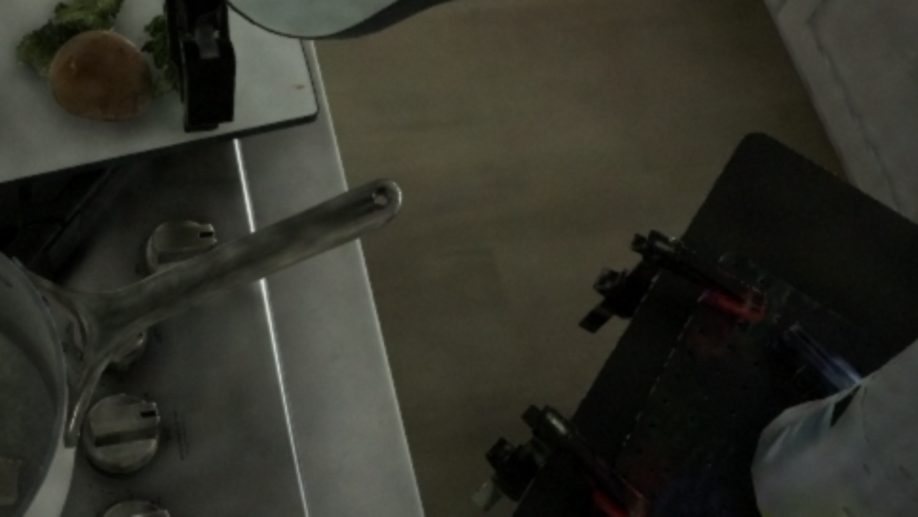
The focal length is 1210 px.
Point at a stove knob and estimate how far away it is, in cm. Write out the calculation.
Pixel: (126, 447)
Endpoints: (120, 395), (120, 473)
Size in the image = 473 - 395 = 78 px
Physical size ≈ 4.4 cm
Distance from the camera = focal length × physical size / size in the image = 1210 × 4.4 / 78 = 68.3 cm
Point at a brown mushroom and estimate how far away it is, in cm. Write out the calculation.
Pixel: (107, 84)
Endpoints: (49, 76), (151, 76)
Size in the image = 151 - 49 = 102 px
Physical size ≈ 6.2 cm
Distance from the camera = focal length × physical size / size in the image = 1210 × 6.2 / 102 = 73.5 cm
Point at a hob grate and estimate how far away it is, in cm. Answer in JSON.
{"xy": [54, 255], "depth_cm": 75.3}
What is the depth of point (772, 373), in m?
1.01
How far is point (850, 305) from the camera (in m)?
1.07
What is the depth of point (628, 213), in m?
1.96
